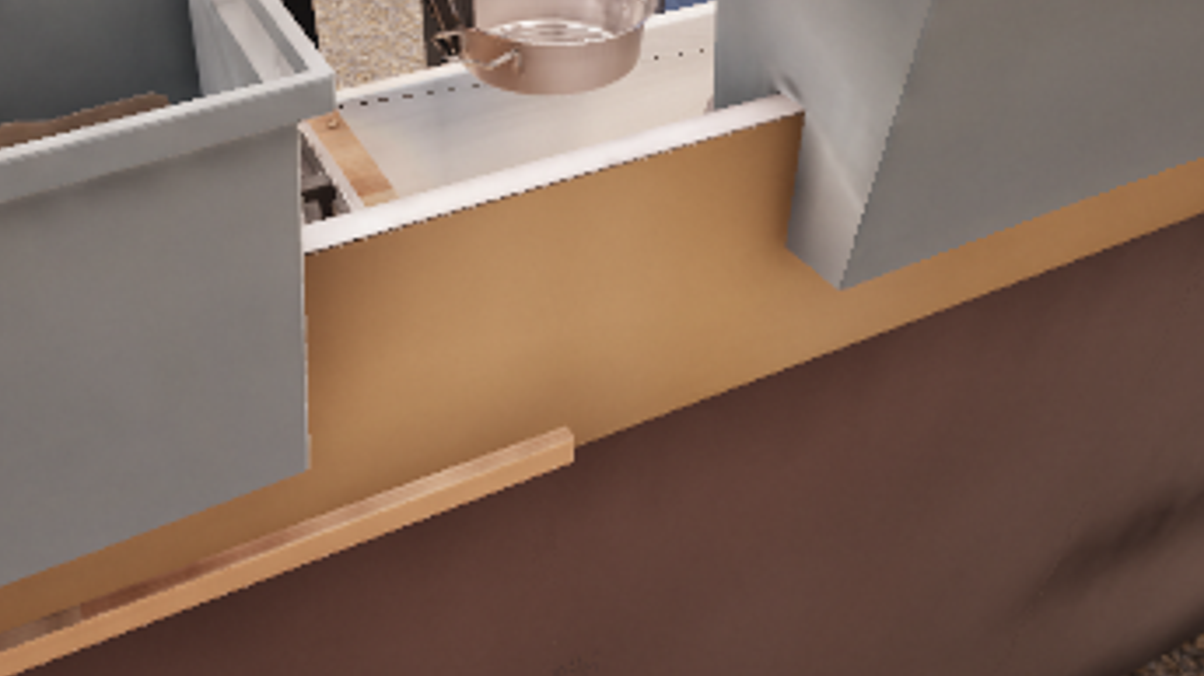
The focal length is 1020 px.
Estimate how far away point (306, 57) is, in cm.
18.2
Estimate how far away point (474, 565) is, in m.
0.356
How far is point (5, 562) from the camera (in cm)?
22.8
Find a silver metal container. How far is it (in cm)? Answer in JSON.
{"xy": [540, 26], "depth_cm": 52.6}
